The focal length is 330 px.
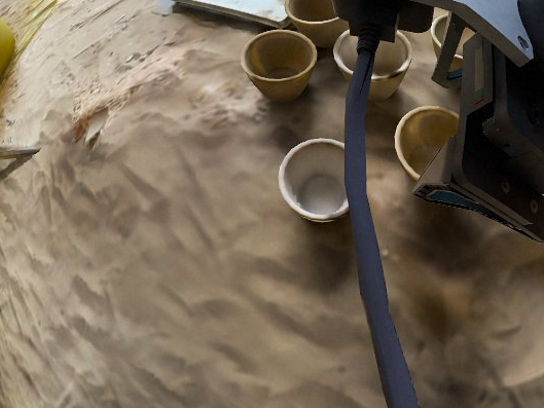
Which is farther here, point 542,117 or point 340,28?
point 340,28

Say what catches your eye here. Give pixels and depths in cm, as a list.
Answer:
- clay cup (289, 69): 28.4 cm

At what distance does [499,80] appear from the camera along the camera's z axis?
89mm

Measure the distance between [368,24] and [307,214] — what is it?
5.01 inches

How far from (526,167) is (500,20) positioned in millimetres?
53

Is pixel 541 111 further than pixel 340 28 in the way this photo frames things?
No

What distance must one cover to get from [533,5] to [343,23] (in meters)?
0.192

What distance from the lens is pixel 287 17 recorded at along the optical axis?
292 mm

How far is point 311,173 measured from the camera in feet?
0.801

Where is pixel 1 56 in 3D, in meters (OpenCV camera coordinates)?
(-0.592, -0.350, 0.504)

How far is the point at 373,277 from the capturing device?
0.208 feet

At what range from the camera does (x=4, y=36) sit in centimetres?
50.0

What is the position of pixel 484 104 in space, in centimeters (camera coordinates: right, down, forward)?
(7.4, -3.5, 9.4)

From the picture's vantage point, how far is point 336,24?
0.804 feet

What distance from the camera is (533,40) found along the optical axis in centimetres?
8.1

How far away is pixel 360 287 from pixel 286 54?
256 millimetres

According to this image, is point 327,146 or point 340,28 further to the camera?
point 340,28

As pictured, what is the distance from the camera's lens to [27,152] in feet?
1.266
